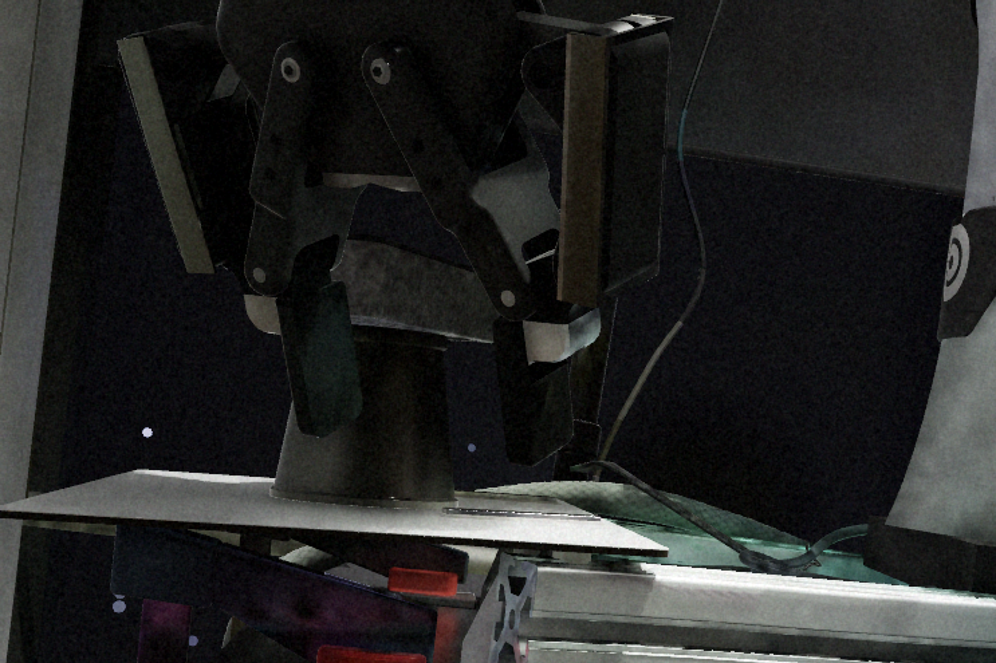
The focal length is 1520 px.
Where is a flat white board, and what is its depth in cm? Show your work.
Location: (141, 504)
Endpoints: (49, 492), (621, 526)
Size in pixels = sqrt((621 - 49)^2 + (526 - 492)^2) = 573 px
Physical size: about 20.1 cm
Depth = focal length * physical size / size in pixels = 1520 * 20.1 / 573 = 53.3 cm
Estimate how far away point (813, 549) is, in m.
0.720
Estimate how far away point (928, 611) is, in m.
0.530
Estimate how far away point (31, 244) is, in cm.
135.6
